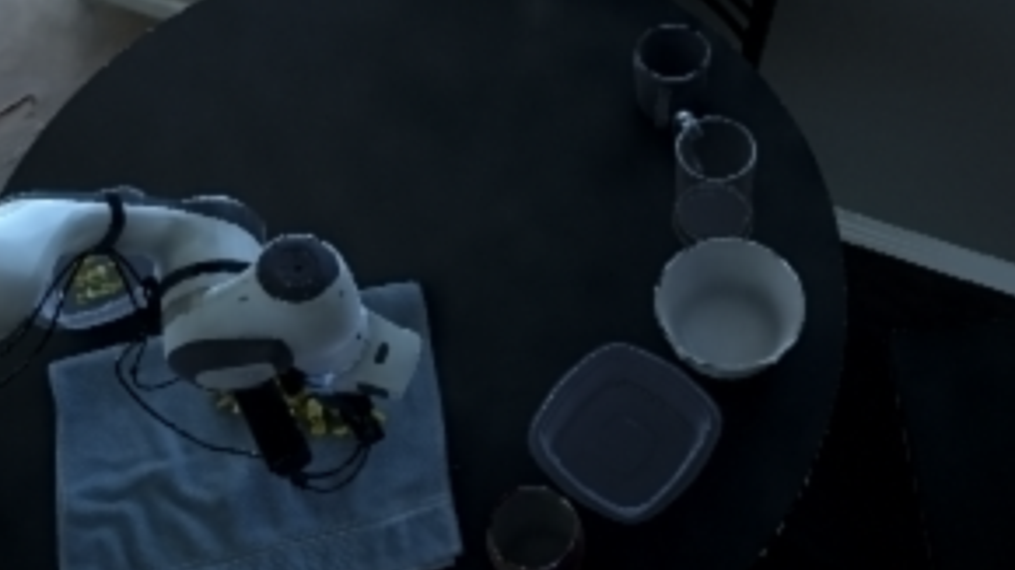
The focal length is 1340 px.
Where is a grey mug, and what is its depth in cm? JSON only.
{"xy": [670, 54], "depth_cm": 167.2}
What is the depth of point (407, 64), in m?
1.765
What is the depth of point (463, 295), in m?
1.556
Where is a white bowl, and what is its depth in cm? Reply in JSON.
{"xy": [750, 316], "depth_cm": 150.3}
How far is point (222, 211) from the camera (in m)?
1.238
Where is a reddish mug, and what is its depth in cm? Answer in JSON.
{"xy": [551, 536], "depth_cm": 137.9}
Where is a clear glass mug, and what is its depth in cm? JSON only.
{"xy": [719, 148], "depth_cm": 153.4}
